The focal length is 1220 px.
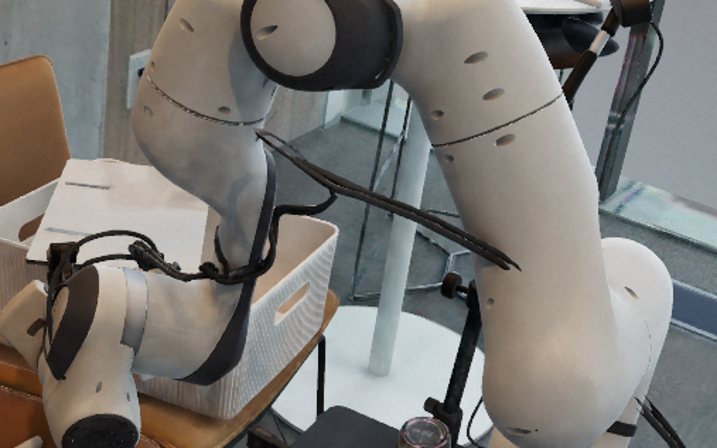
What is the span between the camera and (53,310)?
3.786ft

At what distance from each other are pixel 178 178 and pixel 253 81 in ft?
0.364

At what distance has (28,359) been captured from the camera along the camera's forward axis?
1.225 metres

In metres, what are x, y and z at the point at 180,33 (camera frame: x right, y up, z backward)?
(-0.143, 0.153, -0.975)

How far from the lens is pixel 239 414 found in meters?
1.508

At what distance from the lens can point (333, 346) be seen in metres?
2.955

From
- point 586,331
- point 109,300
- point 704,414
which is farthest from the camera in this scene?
point 704,414

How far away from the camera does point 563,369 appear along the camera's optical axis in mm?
868

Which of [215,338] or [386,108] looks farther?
[386,108]

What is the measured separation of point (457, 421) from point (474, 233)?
0.514 metres

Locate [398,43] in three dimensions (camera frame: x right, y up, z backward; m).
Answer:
(0.029, 0.131, -0.883)

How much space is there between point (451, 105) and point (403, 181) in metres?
1.747

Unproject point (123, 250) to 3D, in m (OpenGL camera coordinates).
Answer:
(-0.278, -0.032, -1.448)

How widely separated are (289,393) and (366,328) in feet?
1.182

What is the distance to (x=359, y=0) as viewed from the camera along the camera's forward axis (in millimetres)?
866

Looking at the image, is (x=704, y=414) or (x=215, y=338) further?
(x=704, y=414)

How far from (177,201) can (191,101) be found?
61.7 cm

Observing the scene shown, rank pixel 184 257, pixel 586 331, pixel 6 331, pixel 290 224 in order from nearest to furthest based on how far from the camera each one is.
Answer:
pixel 586 331, pixel 6 331, pixel 184 257, pixel 290 224

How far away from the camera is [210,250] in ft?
5.621

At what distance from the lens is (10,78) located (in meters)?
1.670

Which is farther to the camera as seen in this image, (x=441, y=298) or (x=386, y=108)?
(x=441, y=298)

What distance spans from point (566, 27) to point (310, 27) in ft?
6.815

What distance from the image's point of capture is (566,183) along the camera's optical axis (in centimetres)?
91.0
